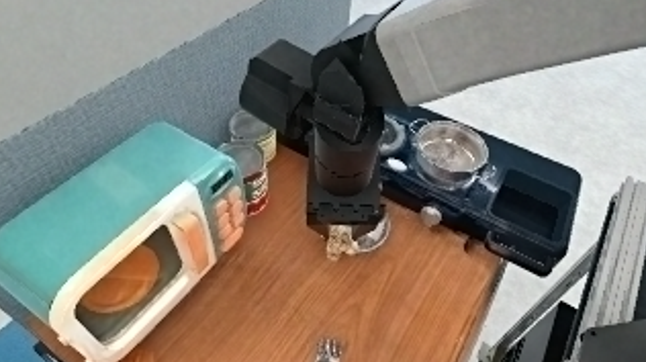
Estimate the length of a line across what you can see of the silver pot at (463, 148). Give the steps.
True size: about 9.6 cm
Opposite edges: (417, 150), (488, 150)
Size in pixels = 488 - 417 = 71 px
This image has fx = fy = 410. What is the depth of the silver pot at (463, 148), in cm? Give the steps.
Depth = focal length * true size / size in pixels = 410 * 9.6 / 71 = 55.4 cm
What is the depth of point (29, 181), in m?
0.383
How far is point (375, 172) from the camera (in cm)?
42.5
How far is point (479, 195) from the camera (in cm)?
56.1
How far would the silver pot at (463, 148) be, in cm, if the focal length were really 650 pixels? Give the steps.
Depth = focal length * true size / size in pixels = 650 * 9.6 / 71 = 87.9 cm
